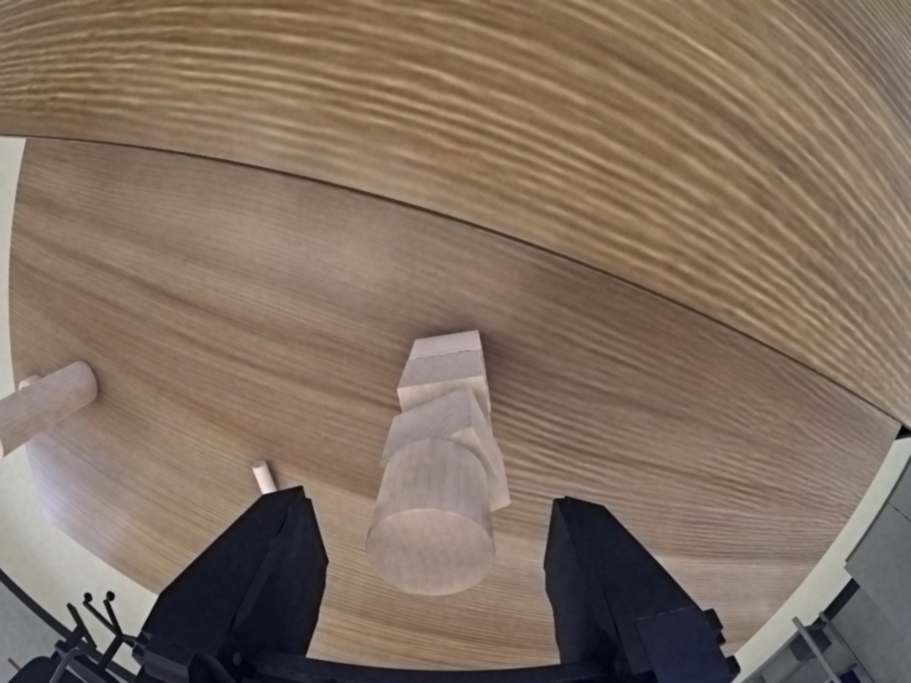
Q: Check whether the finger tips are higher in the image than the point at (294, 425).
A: No.
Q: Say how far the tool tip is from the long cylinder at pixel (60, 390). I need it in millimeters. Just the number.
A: 255
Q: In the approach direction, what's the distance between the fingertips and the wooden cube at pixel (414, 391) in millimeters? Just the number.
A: 55
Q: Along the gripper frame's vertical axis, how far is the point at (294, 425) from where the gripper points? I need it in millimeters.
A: 34 down
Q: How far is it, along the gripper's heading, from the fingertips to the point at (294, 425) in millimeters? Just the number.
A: 115
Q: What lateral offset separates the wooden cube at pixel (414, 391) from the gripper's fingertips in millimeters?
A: 9 left
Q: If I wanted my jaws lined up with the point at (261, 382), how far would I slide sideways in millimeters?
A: 99 left
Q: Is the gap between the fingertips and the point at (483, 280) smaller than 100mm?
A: No.
